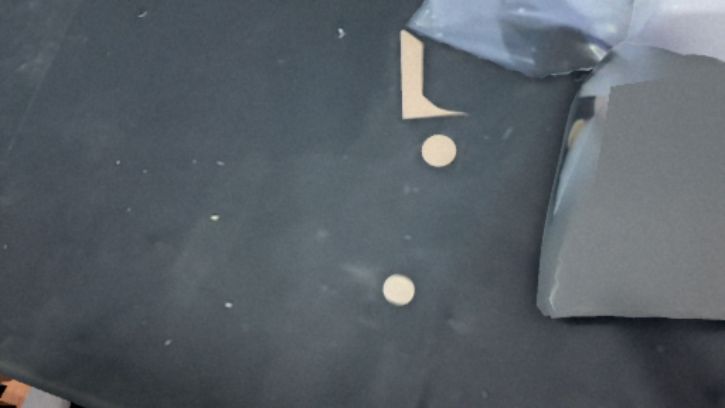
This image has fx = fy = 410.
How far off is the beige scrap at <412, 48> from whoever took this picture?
Somewhere near 229 mm.
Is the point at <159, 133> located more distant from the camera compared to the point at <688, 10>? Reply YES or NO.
YES
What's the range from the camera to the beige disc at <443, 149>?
210 mm, roughly.
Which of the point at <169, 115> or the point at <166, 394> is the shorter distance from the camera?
I'd say the point at <166, 394>.
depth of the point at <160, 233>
The point at <160, 233> sits about 221 mm away.
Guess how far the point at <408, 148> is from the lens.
Somewhere near 215 mm.
